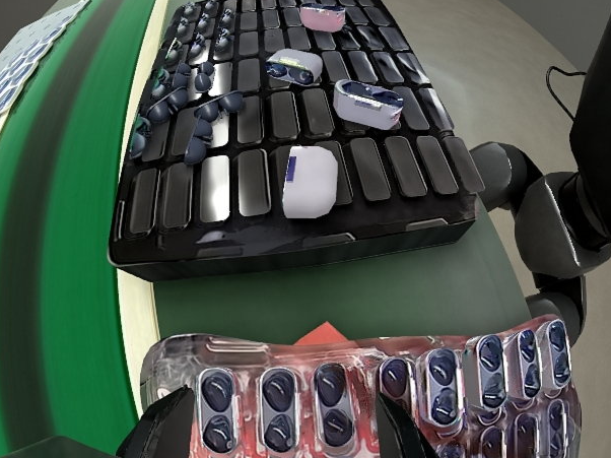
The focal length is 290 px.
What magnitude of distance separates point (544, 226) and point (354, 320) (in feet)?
0.85

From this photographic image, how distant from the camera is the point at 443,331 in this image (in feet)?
0.76

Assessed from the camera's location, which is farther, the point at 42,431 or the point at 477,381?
the point at 42,431

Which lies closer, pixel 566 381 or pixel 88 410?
pixel 566 381

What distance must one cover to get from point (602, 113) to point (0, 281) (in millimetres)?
722

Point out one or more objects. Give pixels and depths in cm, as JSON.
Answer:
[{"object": "slate blue double cup", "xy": [206, 81], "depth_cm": 26.7}]

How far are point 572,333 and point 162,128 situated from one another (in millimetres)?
517

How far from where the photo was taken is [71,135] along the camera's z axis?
355 millimetres

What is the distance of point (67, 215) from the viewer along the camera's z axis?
0.29 m

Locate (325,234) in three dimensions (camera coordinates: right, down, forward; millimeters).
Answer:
(14, 4, 214)

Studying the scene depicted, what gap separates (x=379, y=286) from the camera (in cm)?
25.0

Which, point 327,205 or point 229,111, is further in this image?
point 229,111

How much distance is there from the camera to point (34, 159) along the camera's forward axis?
1.126 feet

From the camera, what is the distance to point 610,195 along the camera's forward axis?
0.522 feet

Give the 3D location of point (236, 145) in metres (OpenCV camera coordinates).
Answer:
(-0.060, -0.074, 0.248)

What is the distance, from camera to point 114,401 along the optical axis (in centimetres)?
20.9

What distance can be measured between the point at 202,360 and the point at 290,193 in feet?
0.41

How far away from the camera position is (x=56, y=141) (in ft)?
1.16
